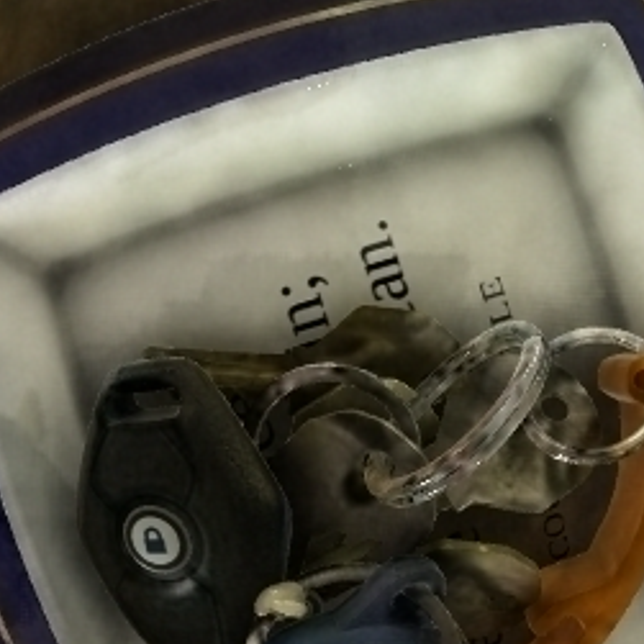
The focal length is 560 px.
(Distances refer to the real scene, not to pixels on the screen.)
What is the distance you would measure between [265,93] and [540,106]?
0.156 ft

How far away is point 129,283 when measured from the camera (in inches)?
3.57

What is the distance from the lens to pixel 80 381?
9.0 cm

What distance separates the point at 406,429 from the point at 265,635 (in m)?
0.035

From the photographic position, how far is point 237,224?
3.57 inches

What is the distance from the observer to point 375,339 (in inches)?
3.38

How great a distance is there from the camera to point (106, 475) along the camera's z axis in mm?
72

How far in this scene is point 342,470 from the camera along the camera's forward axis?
76mm

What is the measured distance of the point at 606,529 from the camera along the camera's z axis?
0.079 metres

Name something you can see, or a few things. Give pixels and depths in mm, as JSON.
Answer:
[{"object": "black car key", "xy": [214, 529], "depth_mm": 69}, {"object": "keys", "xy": [393, 455], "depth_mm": 74}]

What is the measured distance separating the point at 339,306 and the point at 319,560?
39 millimetres

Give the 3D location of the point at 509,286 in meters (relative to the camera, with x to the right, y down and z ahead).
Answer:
(0.031, -0.006, 0.089)

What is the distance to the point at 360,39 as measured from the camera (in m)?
0.071

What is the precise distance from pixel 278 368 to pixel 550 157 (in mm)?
59

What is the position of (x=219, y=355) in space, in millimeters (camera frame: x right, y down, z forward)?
(-16, 5, 86)
